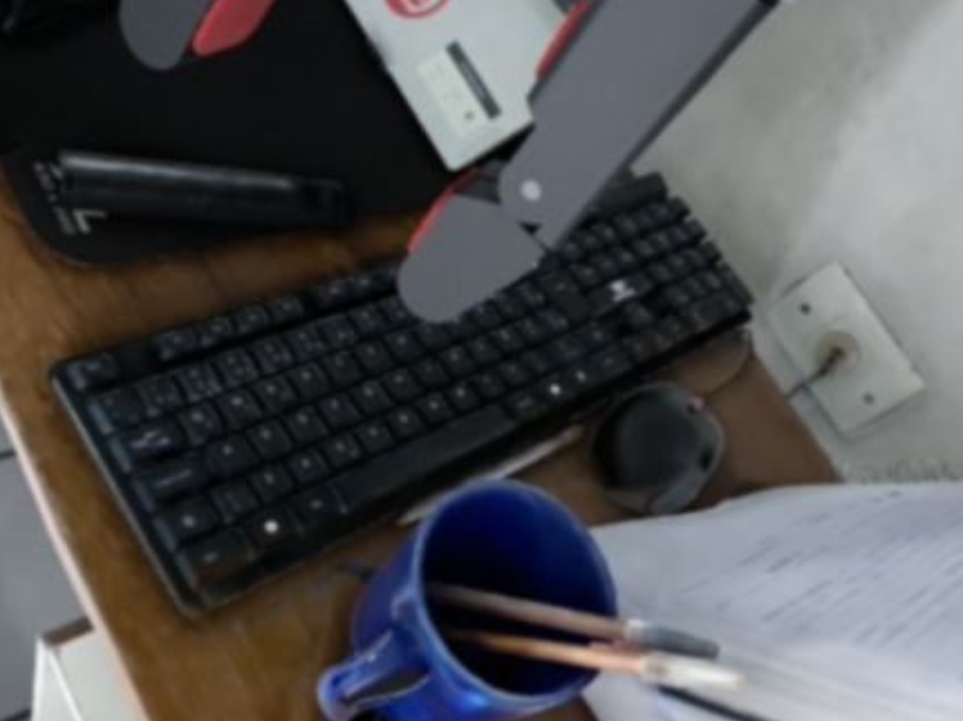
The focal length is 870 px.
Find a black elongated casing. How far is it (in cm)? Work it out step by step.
Position in the image: (265, 204)
Endpoints: (60, 179), (346, 211)
Size in pixels = √((346 − 60)² + (211 − 179)²) = 288 px
True size ≈ 14.1 cm
Depth = focal length × true size / size in pixels = 870 × 14.1 / 288 = 42.6 cm
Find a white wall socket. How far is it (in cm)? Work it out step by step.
Position in the image: (802, 319)
Endpoints: (802, 283), (886, 410)
Size in pixels = √((886 − 802)² + (410 − 283)²) = 152 px
True size ≈ 11.3 cm
Depth = focal length × true size / size in pixels = 870 × 11.3 / 152 = 64.7 cm
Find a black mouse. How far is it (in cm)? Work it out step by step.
Position in the image: (655, 444)
Endpoints: (602, 416), (706, 479)
Size in pixels = √((706 − 602)² + (479 − 416)²) = 122 px
True size ≈ 6.8 cm
Depth = focal length × true size / size in pixels = 870 × 6.8 / 122 = 48.5 cm
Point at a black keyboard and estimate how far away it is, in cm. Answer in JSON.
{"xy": [272, 401], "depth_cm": 39.3}
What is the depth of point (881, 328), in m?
0.623
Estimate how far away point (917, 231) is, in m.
0.588
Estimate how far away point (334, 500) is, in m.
0.384
